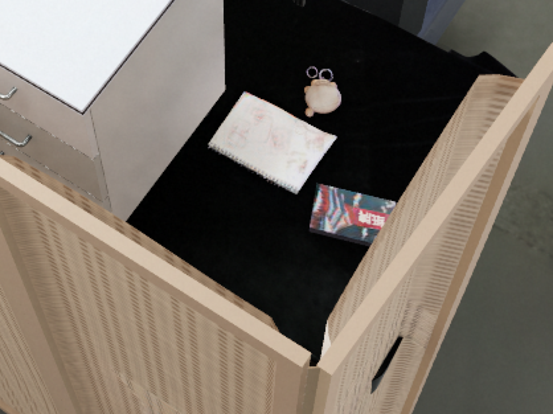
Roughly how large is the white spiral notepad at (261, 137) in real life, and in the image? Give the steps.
Real span ≈ 20.4 cm
Endpoints: (226, 118), (315, 166)
Span in the image = √((315 - 226)² + (166 - 118)²) = 101 px
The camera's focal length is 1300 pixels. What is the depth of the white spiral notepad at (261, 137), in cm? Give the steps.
Distance from the camera = focal length × real span / span in the image = 1300 × 20.4 / 101 = 262.6 cm
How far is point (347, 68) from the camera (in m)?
2.637
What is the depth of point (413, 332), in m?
2.345
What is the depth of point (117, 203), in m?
2.371
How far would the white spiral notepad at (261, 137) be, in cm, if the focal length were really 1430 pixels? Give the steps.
Distance from the camera = focal length × real span / span in the image = 1430 × 20.4 / 101 = 288.8 cm
